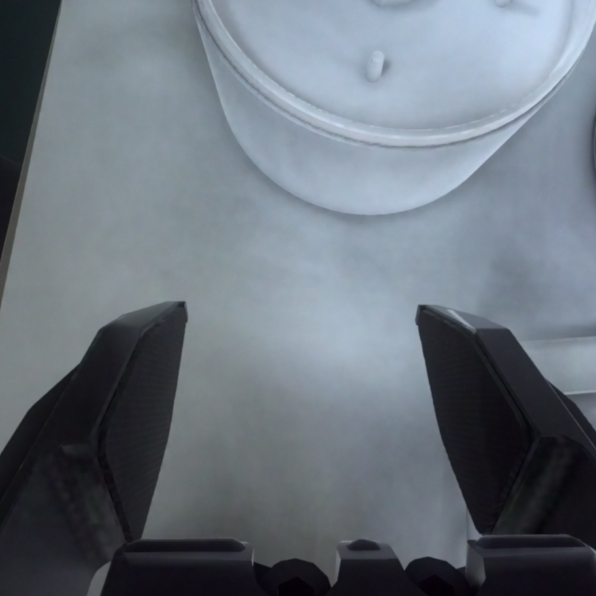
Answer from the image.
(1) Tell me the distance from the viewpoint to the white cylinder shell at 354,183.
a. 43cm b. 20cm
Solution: b. 20cm
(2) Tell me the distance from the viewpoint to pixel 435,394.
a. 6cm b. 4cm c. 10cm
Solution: c. 10cm
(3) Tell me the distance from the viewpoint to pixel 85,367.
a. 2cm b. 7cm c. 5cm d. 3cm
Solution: b. 7cm
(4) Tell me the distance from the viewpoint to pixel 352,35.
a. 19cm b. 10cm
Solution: a. 19cm
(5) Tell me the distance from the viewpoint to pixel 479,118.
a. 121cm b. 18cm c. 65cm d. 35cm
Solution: b. 18cm
